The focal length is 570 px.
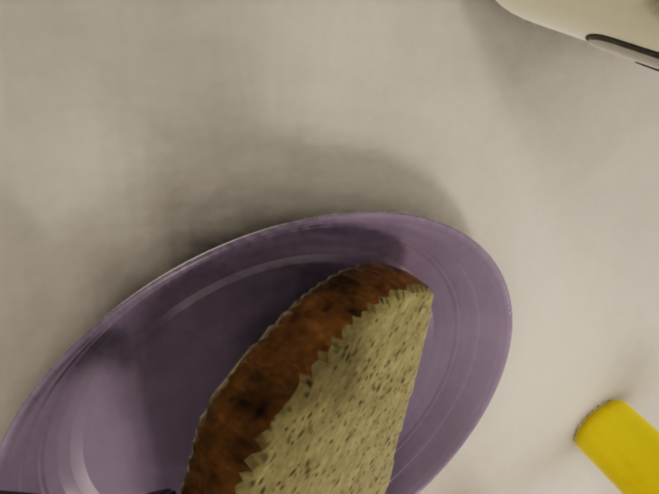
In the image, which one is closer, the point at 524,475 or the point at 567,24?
the point at 567,24

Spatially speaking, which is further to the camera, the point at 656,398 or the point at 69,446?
the point at 656,398

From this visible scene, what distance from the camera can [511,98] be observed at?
0.200 m

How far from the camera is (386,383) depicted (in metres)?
0.191

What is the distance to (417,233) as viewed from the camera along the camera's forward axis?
0.189 metres

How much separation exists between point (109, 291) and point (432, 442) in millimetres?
174

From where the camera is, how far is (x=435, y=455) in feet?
0.890

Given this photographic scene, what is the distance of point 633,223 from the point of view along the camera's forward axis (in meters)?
0.283

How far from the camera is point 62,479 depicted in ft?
0.624

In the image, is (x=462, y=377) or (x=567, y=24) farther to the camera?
(x=462, y=377)

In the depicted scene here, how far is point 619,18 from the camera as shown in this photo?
117mm

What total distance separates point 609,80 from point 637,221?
9.5 centimetres

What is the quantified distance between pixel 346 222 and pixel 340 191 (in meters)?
0.019

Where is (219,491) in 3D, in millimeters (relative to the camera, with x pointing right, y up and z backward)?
(-27, -60, -139)

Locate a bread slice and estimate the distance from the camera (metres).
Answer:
(294, 439), 0.146 metres

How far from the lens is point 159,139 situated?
0.151 metres

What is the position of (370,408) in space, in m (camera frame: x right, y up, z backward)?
(0.014, -0.054, -0.188)

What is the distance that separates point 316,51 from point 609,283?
8.89 inches
